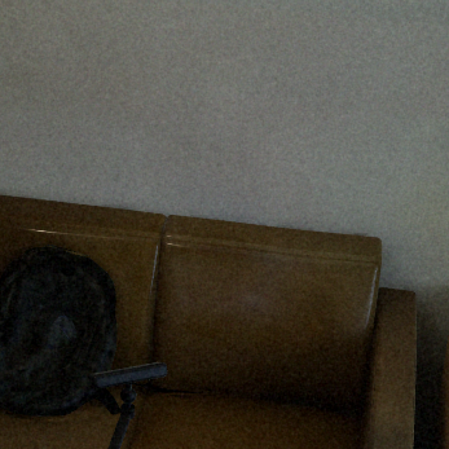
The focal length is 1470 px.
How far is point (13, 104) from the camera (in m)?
3.97
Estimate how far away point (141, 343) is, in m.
4.04
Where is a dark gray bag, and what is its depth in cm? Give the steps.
Position in the image: (60, 291)
Edge pixels: (24, 415), (69, 250)
Apparent size = sqrt((69 - 24)^2 + (415 - 250)^2) = 171 px
True size: about 46.5 cm
Depth = focal length * true size / apparent size = 1470 * 46.5 / 171 = 399.7 cm
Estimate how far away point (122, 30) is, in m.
3.78
